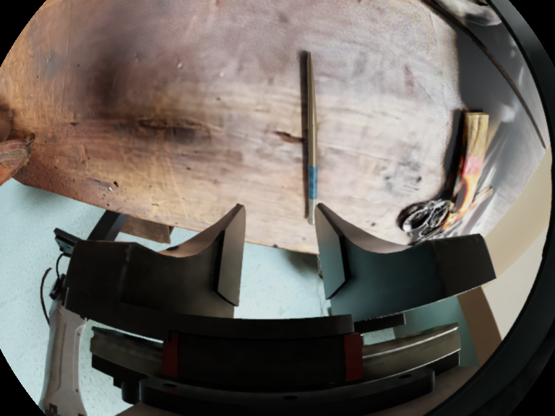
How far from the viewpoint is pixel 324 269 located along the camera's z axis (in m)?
0.121

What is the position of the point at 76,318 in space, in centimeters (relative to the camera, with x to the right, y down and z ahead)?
(-32.2, 17.8, 20.2)

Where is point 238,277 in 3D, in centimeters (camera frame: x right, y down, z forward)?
(-2.3, 4.2, 12.3)

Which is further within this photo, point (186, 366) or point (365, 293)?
point (365, 293)

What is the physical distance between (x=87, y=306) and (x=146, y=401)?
2.1cm

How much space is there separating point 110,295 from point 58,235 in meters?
0.504

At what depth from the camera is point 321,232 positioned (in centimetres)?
12.6

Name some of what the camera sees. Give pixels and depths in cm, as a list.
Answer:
- flat yellow block (473, 134): 16.4 cm

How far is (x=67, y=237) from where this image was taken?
286 millimetres

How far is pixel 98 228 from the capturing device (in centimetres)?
35.5

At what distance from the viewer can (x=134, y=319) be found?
2.7cm

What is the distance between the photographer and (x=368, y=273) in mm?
64

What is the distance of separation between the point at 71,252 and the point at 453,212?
702 mm

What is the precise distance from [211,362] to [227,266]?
7.4 cm

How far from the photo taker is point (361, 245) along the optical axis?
0.240 feet

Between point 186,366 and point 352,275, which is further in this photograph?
point 352,275

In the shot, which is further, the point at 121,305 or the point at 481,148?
the point at 481,148

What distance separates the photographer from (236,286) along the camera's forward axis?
11.6 cm
